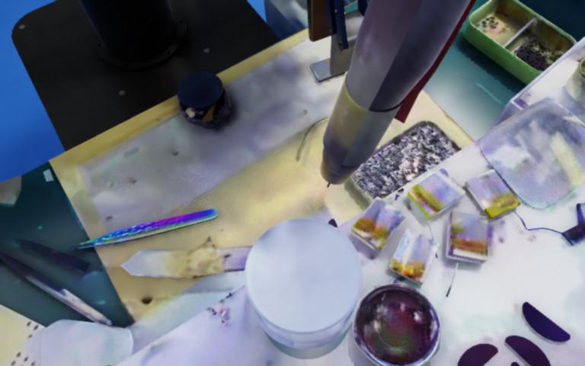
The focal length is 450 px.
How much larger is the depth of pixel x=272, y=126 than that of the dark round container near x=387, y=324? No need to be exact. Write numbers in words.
Sixteen centimetres
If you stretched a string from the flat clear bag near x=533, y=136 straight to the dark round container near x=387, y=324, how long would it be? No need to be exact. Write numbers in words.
Sixteen centimetres
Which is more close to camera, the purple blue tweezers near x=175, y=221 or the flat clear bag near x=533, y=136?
The flat clear bag
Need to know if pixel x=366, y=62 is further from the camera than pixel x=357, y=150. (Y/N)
N
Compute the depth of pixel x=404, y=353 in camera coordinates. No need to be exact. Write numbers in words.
Twenty-five centimetres
